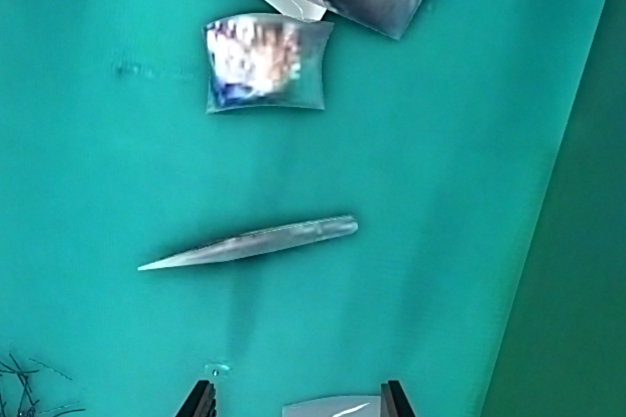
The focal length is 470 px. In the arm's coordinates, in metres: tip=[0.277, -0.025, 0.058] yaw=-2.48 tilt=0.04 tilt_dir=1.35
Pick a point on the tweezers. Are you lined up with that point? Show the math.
Tweezers: pixel (290, 238)
Spot straight below the gripper: (302, 367)
Offset right in the image ≈ -0.004 m
Offset up in the image ≈ 0.065 m
Image right, in the arm's axes = (cos(yaw), sin(yaw)) = (cos(-2.48), sin(-2.48)) = (-0.789, -0.614)
Image up, in the arm's axes = (-sin(yaw), cos(yaw)) = (0.614, -0.789)
Move = offset right × image right + offset up × image up = -0.004 × (-0.789, -0.614) + 0.065 × (0.614, -0.789) = (0.043, -0.049) m
Goal = tip + move = (0.277, -0.025) + (0.043, -0.049) = (0.320, -0.074) m
Length of the move = √(0.043² + (-0.049)²) = 0.065 m
Lined up (within 0.02 m)? 0.065 ≥ 0.02, so no
